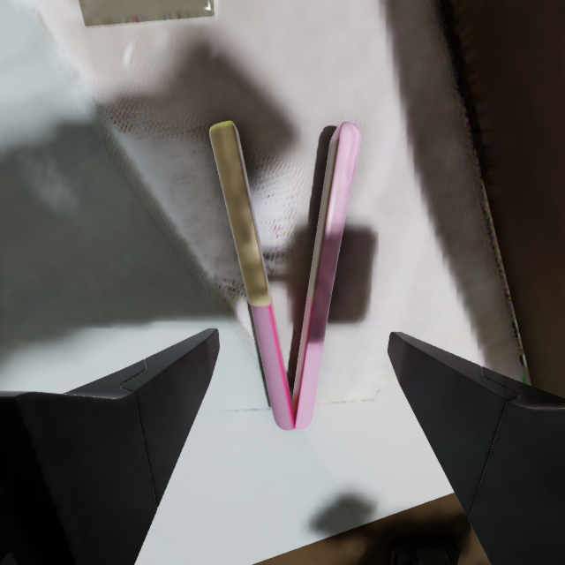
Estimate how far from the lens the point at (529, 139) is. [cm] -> 11.0 cm
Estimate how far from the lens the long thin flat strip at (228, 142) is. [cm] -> 11.6 cm
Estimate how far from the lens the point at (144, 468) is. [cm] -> 6.1 cm
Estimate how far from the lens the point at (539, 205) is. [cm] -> 11.9 cm
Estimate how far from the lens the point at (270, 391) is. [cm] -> 16.4 cm
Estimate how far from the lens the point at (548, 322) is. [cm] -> 14.8 cm
